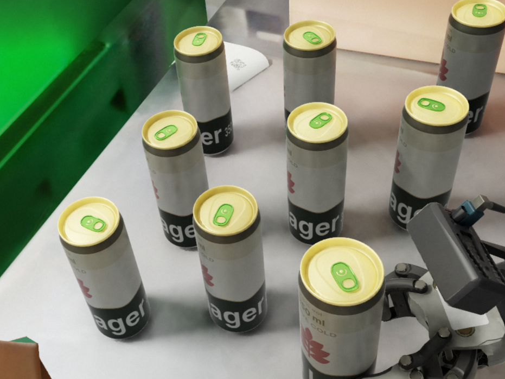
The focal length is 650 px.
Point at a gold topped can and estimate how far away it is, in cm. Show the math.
Position in the image: (327, 358)
Endpoints: (300, 322), (381, 322)
Size in pixels = 381 - 300 = 81 px
True size ≈ 5.5 cm
Distance from the camera = focal length · true size / size in pixels = 650 · 5.5 / 81 = 44.1 cm
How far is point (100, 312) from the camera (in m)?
0.600
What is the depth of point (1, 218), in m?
1.058
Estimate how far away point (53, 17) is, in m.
1.089
